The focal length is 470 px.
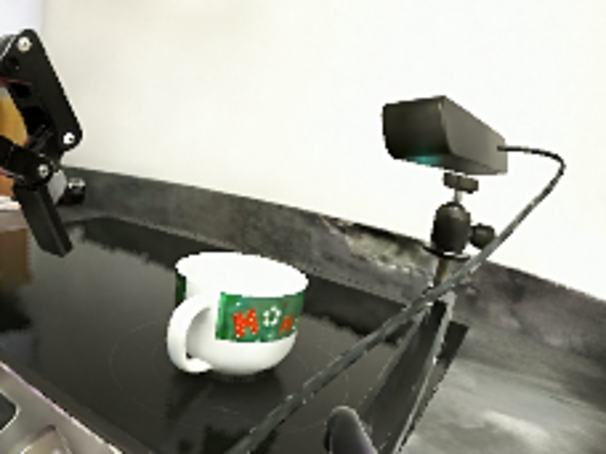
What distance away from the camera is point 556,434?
39.8 centimetres

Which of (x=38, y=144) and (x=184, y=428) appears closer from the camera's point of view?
(x=38, y=144)

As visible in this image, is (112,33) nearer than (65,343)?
No

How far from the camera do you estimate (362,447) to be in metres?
0.090

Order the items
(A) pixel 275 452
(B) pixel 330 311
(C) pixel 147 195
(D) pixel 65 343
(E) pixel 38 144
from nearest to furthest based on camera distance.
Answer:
(E) pixel 38 144, (A) pixel 275 452, (D) pixel 65 343, (B) pixel 330 311, (C) pixel 147 195

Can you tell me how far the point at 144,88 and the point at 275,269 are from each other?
2.382 ft

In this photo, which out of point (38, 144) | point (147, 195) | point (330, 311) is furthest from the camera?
point (147, 195)

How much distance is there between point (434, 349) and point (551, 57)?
64.3cm

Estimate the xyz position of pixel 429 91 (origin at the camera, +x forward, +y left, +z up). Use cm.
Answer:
(74.4, -21.0, 22.5)

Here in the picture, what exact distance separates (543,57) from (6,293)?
2.741 ft

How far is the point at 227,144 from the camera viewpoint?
93.1cm

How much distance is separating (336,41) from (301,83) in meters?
0.102

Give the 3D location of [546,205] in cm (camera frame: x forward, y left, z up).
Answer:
(67.7, -37.9, 4.8)

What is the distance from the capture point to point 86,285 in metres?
0.570

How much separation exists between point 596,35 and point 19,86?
0.763 metres

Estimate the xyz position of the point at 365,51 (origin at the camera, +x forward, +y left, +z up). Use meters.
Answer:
(0.785, -0.115, 0.304)

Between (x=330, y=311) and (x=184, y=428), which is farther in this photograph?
(x=330, y=311)

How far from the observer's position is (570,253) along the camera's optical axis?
66.3cm

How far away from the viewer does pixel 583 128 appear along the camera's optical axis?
2.093 ft

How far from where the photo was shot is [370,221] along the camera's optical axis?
81.3 centimetres

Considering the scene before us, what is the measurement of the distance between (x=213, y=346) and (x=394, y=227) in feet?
1.586

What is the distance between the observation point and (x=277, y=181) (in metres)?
0.888

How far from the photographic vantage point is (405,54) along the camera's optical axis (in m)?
0.754
